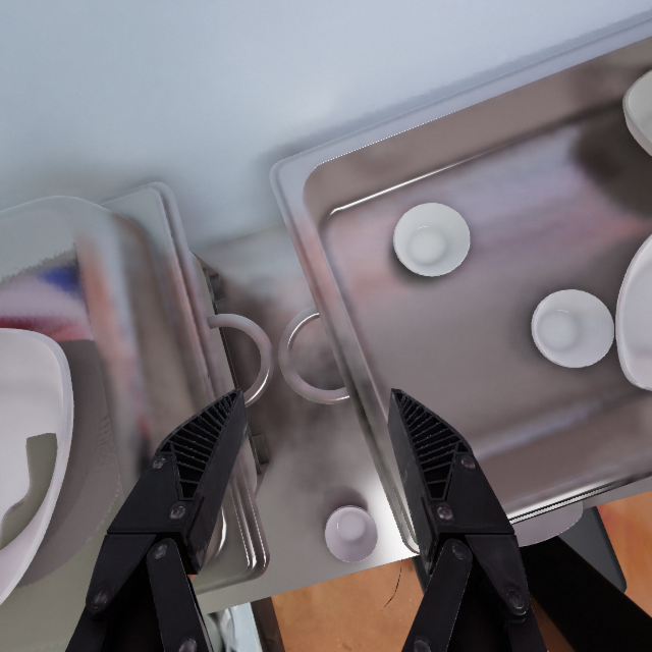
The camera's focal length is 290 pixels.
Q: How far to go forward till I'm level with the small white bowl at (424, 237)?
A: 17.1 cm
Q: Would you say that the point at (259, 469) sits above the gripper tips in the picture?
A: No
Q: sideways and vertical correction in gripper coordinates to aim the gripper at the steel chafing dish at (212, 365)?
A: Left: 8.7 cm / down: 2.4 cm
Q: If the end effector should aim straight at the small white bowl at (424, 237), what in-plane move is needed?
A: Right: 10.4 cm / up: 5.8 cm
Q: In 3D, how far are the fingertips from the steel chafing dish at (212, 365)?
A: 11.0 cm
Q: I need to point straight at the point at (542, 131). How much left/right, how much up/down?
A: Right: 22.7 cm / up: 15.5 cm
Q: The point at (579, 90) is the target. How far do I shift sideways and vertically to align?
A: Right: 23.4 cm / up: 18.4 cm
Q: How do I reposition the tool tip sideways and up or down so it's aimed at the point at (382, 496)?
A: Right: 8.4 cm / down: 28.9 cm
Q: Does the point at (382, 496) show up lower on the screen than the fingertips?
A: Yes
